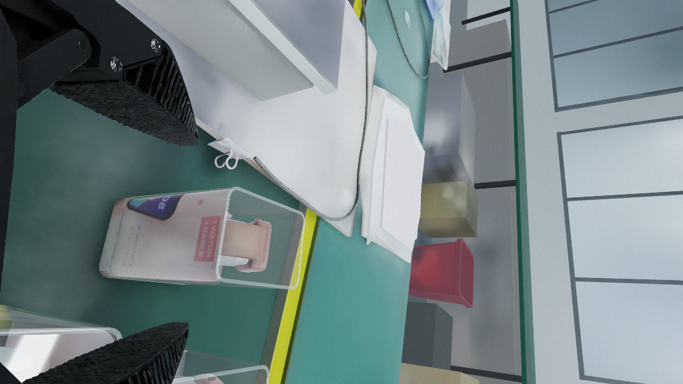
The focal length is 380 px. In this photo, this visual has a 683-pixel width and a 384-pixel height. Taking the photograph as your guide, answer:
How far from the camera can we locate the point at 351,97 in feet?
2.109

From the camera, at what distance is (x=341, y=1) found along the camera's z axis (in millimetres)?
433

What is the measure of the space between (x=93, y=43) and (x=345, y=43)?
578mm

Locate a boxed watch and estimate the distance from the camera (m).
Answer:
(170, 225), 0.267 m

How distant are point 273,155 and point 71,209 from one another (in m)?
0.214

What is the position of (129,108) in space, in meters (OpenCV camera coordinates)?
(-0.077, -0.031, 0.138)

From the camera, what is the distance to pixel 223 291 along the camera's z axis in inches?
15.91

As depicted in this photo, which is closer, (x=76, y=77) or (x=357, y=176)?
(x=76, y=77)

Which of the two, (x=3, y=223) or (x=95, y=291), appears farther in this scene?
(x=95, y=291)

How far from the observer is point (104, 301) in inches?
11.81

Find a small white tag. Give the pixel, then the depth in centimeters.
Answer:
(223, 145), 38.6 centimeters

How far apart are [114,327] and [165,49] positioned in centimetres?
25.8

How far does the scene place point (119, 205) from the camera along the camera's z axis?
0.308m

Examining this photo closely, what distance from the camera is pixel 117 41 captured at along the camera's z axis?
11.6cm

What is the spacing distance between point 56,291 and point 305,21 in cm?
30.3

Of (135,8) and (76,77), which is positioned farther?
(135,8)

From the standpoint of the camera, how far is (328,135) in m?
0.567

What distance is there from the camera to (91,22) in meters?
0.105

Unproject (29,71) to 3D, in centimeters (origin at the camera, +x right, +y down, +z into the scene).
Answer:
(-7.2, -2.8, 8.6)
